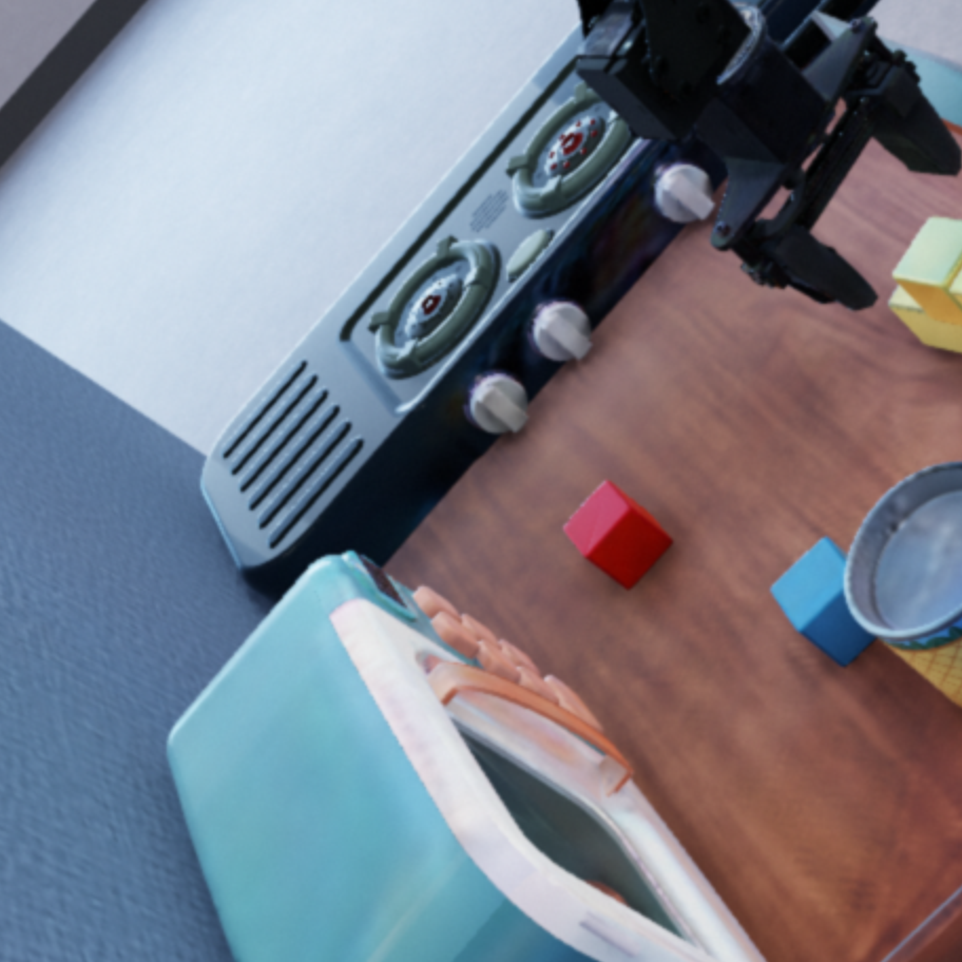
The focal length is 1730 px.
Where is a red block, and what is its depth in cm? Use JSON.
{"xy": [621, 541], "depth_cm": 73.0}
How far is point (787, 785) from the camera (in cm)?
62.1
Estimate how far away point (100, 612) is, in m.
0.722
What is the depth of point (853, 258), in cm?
77.4
